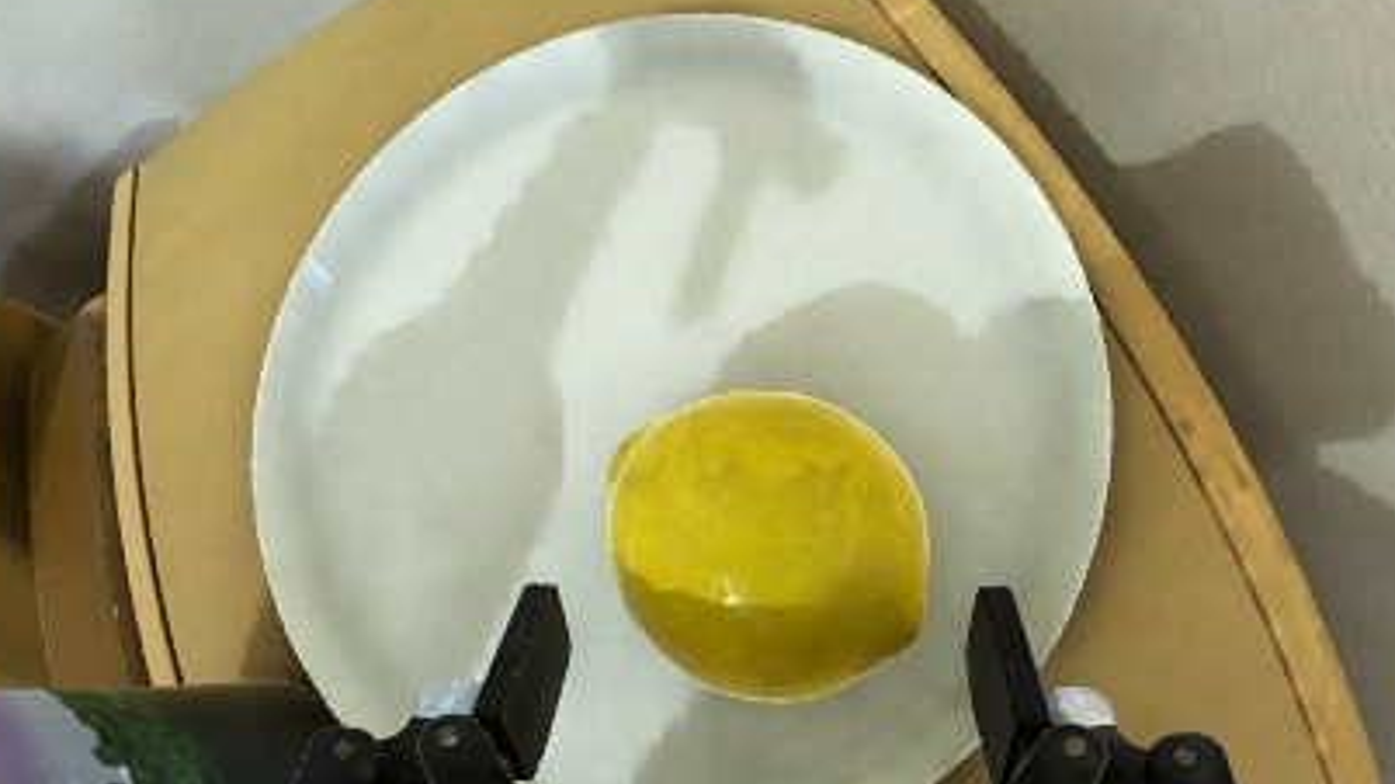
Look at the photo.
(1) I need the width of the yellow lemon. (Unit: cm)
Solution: 6.4 centimeters.
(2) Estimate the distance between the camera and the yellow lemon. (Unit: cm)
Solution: 12.2 centimeters.
